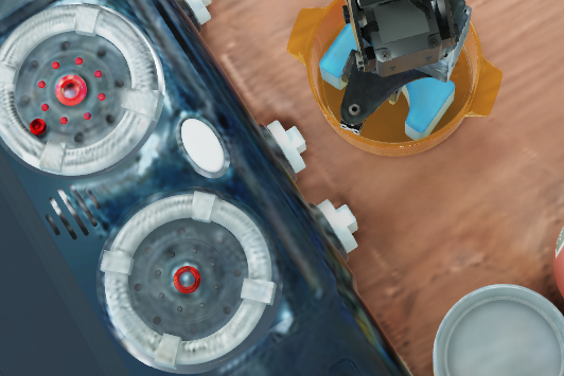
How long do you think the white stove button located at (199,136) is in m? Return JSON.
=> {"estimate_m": 0.030}
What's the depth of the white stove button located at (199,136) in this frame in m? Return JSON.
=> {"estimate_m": 0.908}
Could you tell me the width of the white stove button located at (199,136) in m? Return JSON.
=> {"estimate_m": 0.016}
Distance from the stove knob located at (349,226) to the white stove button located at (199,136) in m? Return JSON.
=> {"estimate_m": 0.087}
